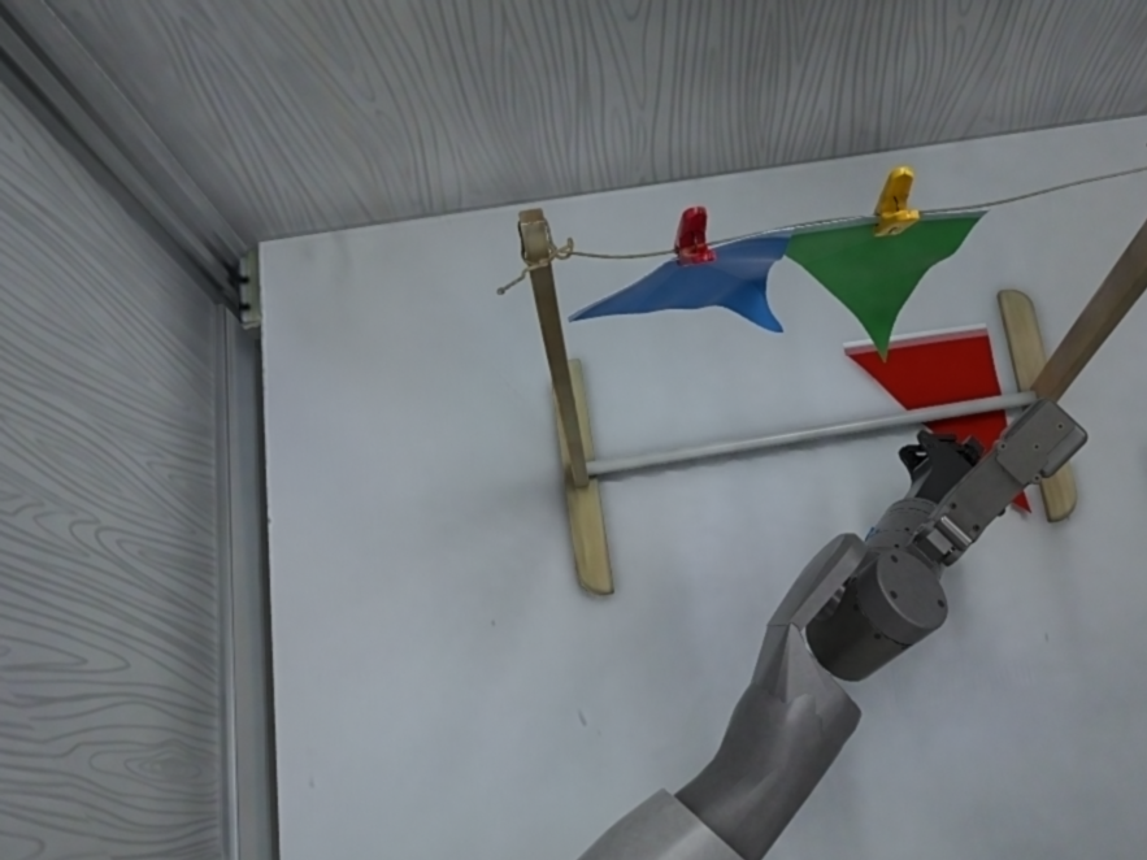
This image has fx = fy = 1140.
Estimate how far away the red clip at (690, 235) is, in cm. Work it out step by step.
True size ≈ 2.8 cm
Opposite edges: (686, 209), (696, 263)
Size in pixels = √((696 − 686)² + (263 − 209)²) = 55 px
Depth = focal length × true size ÷ size in pixels = 1140 × 2.8 ÷ 55 = 58.0 cm
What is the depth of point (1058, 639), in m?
0.987
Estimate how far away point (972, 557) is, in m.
1.010
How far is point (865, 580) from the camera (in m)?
0.705
